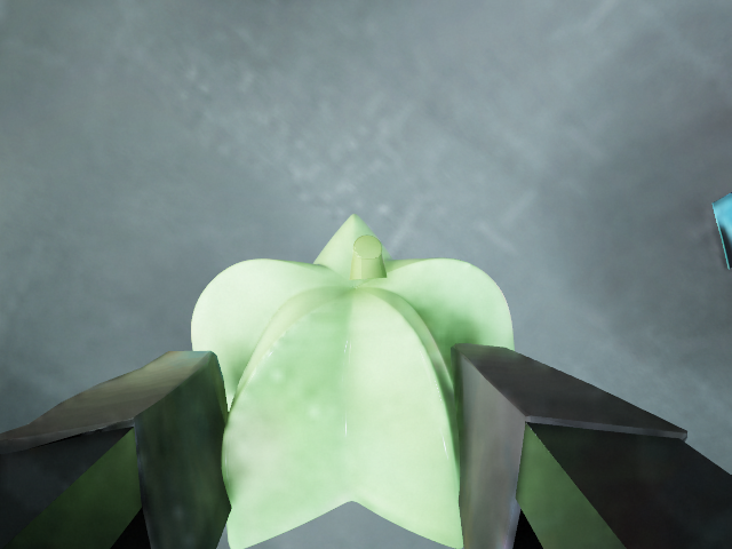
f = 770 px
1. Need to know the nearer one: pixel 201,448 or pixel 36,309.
pixel 201,448
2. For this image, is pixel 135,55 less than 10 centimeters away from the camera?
no
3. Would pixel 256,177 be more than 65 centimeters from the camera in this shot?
no
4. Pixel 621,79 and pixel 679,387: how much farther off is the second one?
4.5 centimeters
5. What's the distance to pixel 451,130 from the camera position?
24.6 centimeters
